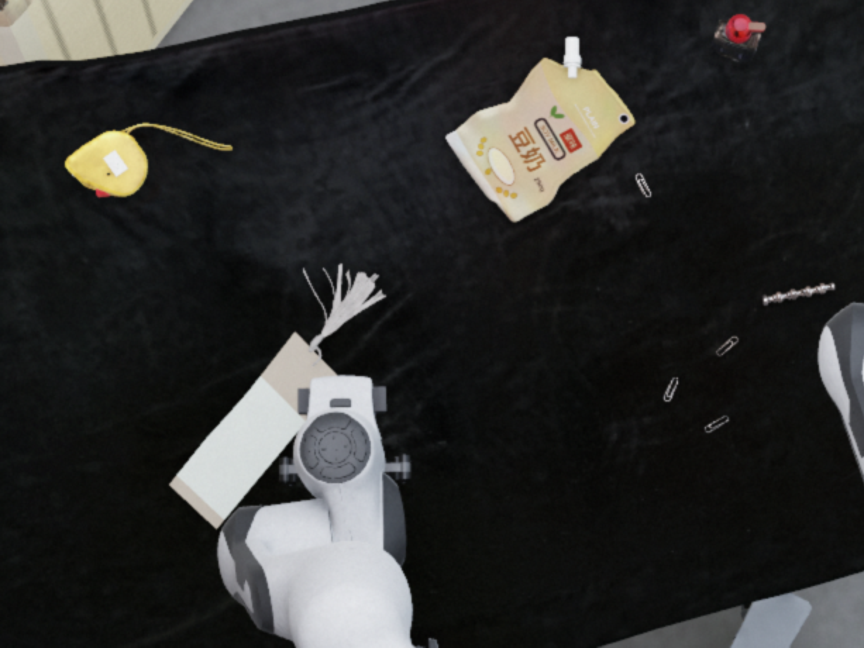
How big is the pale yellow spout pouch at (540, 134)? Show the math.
True size ~ 18.7 cm
Opposite edges: (477, 185), (606, 83)
Apparent size = sqrt((606 - 477)**2 + (185 - 83)**2) = 164 px
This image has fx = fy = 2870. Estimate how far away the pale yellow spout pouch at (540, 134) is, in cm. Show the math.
Distance from the camera = focal length * true size / apparent size = 2870 * 18.7 / 164 = 327.2 cm
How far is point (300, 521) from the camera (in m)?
2.783
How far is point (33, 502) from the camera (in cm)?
312.2
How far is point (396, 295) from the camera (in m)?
3.175
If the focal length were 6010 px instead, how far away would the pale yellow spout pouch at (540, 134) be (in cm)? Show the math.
Distance from the camera = focal length * true size / apparent size = 6010 * 18.7 / 164 = 685.3 cm
